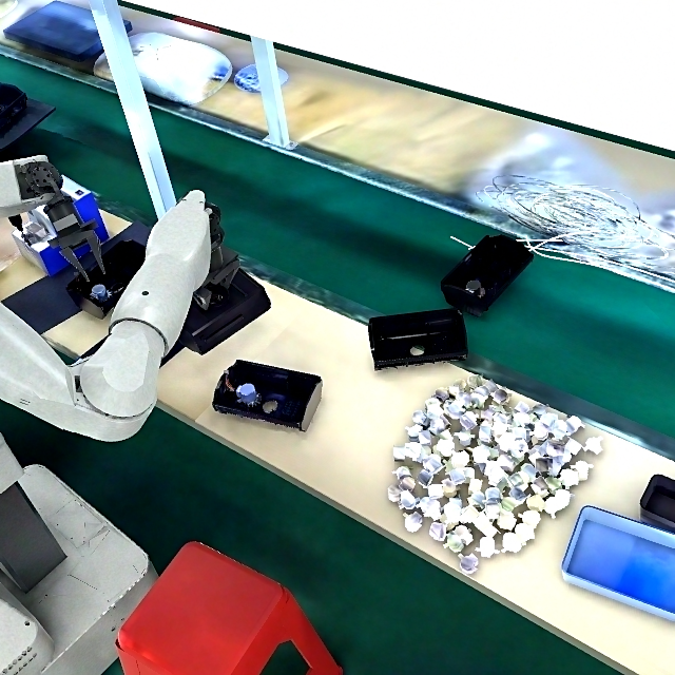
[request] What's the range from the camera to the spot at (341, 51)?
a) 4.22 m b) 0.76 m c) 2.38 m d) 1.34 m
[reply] d
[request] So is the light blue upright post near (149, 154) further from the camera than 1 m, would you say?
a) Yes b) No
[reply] a
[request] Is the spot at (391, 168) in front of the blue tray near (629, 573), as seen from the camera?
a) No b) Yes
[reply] a
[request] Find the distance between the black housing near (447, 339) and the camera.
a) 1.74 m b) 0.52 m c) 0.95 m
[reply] a
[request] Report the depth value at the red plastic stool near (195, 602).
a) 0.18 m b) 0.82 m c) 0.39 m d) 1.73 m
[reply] d
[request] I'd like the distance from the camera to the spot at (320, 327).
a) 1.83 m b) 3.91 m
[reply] a
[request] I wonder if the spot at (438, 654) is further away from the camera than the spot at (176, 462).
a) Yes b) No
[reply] b
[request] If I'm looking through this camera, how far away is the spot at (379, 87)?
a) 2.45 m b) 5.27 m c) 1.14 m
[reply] a
